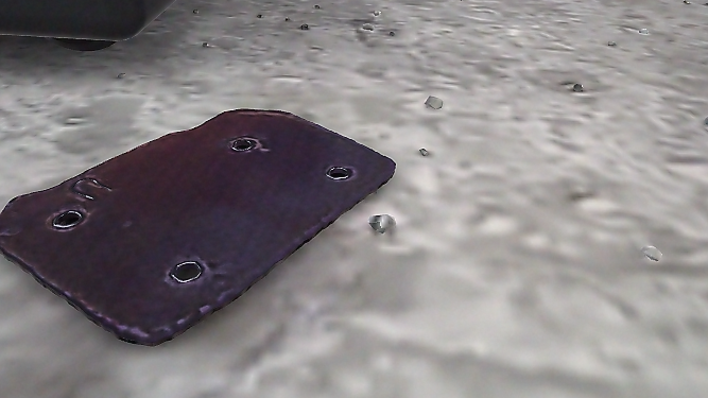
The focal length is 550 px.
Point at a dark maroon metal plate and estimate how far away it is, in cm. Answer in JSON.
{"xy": [97, 260], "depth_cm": 27.5}
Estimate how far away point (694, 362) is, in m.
0.257
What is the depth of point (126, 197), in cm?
32.1
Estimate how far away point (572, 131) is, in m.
0.452
